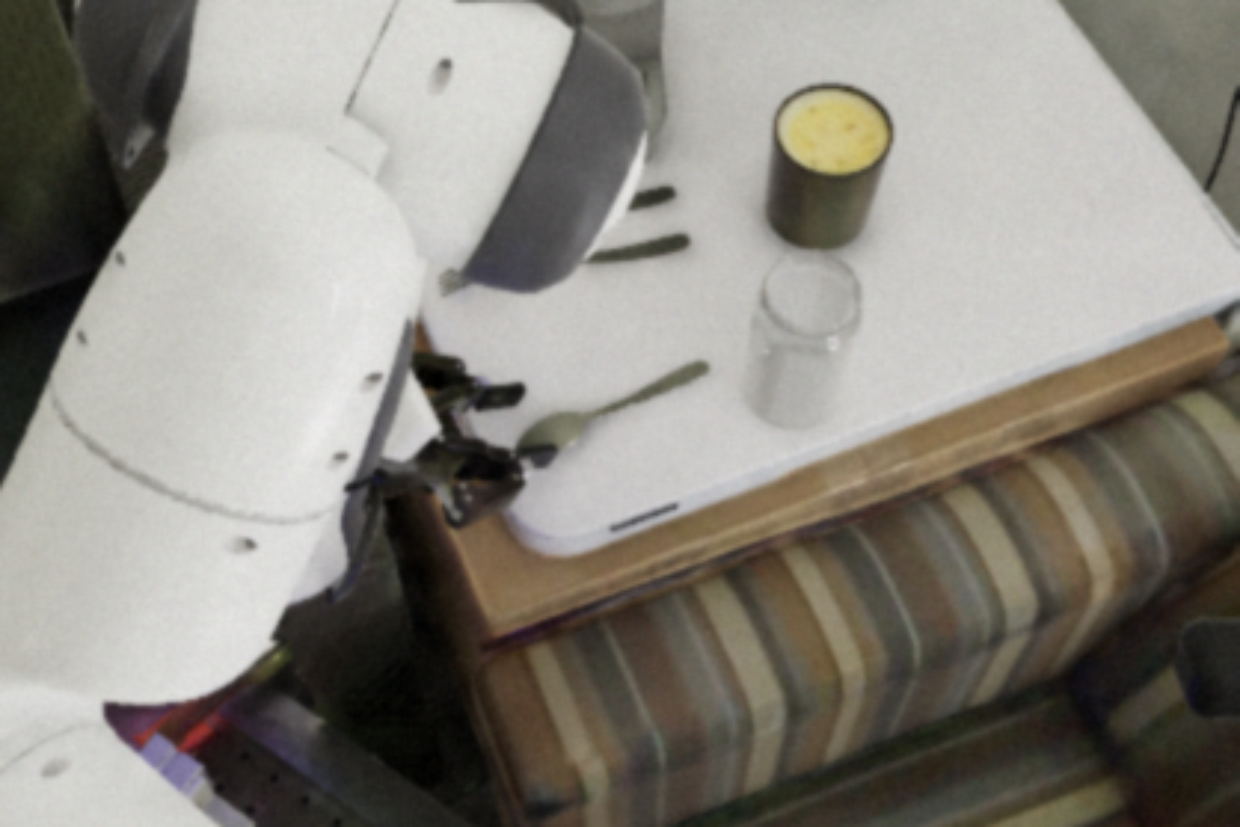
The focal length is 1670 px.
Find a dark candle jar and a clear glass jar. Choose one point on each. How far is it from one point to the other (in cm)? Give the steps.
Dark candle jar: at (829, 161), depth ≈ 123.6 cm
Clear glass jar: at (790, 369), depth ≈ 115.7 cm
Difference across the image ≈ 16.2 cm
Depth difference = 123.6 − 115.7 = 7.9 cm
Straight-line distance = √(difference across the image² + depth difference²) = √(16.2² + 7.9²) = 18.0 cm
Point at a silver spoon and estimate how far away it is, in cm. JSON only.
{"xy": [556, 425], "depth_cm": 123.3}
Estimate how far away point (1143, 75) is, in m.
2.004
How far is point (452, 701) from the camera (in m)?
1.859
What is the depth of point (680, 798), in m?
1.285
